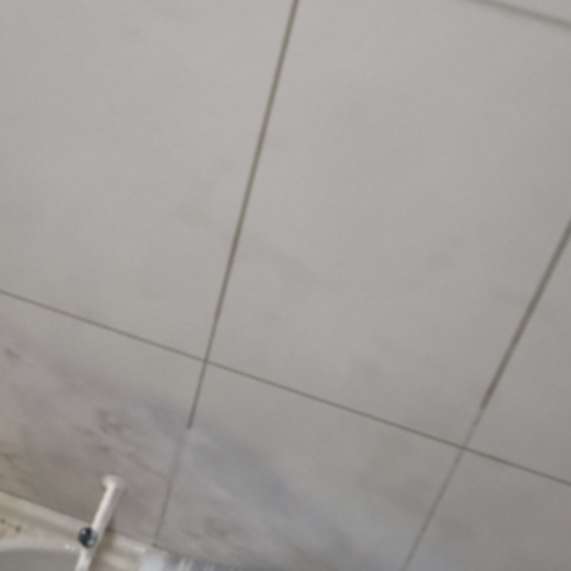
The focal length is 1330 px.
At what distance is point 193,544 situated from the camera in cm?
185.3

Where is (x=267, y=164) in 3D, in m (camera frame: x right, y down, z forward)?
(-0.020, -0.126, 1.411)

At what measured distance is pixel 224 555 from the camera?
1.851 meters

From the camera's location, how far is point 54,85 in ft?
4.632

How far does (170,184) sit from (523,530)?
623 mm

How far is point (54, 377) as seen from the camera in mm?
1704

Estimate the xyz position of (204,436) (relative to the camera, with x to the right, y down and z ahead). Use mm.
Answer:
(-104, 194, 1704)

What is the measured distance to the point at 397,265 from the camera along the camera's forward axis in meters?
1.455

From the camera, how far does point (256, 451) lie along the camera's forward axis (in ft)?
5.568

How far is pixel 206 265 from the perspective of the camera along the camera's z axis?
152.0cm

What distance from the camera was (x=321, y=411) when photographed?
5.325ft

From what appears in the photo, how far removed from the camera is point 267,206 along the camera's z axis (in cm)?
144.5

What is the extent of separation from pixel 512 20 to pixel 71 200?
53.4cm

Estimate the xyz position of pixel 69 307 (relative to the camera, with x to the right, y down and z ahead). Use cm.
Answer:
(-26.4, 2.6, 161.6)
